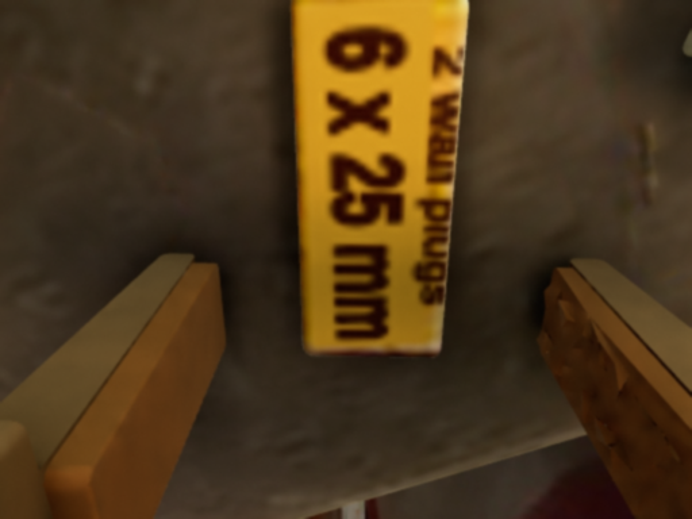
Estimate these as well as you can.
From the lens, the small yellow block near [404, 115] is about 5 cm away.
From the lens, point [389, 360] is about 8 cm away.
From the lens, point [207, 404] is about 8 cm away.
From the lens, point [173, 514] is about 9 cm away.
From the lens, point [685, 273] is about 7 cm away.
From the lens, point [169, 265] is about 6 cm away.
